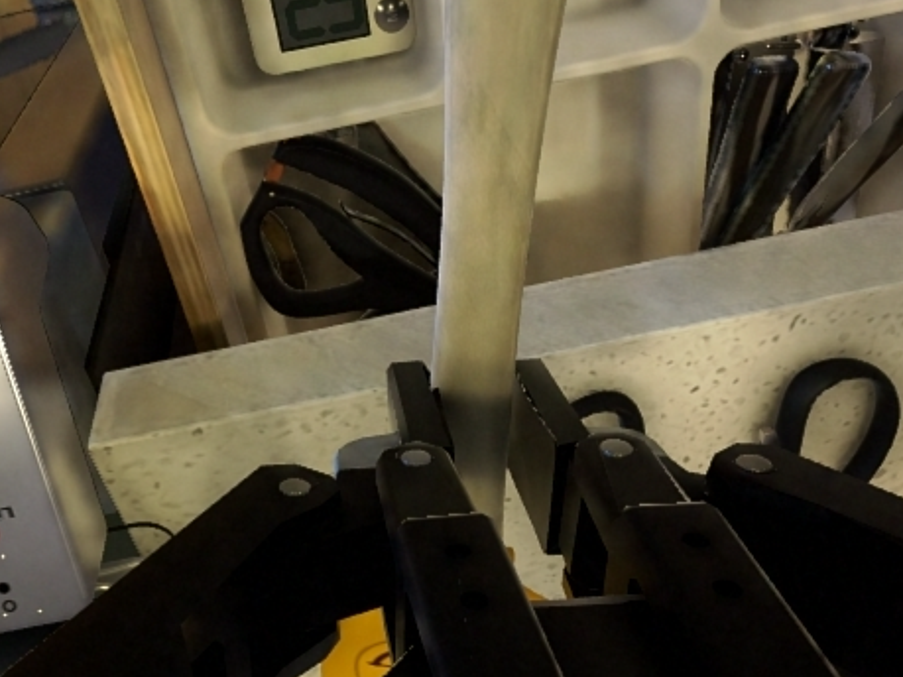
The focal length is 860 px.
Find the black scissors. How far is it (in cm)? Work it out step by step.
Pixel: (366, 258)
Opposite edges: (341, 142), (341, 312)
Size in pixels = 312 - 142 = 170 px
Real size: about 7.1 cm
Distance from the camera = focal length * real size / size in pixels = 860 * 7.1 / 170 = 35.9 cm
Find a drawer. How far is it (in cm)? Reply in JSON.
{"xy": [124, 48], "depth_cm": 25.2}
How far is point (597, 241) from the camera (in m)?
0.40
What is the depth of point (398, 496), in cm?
11.7
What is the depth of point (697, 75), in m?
0.32
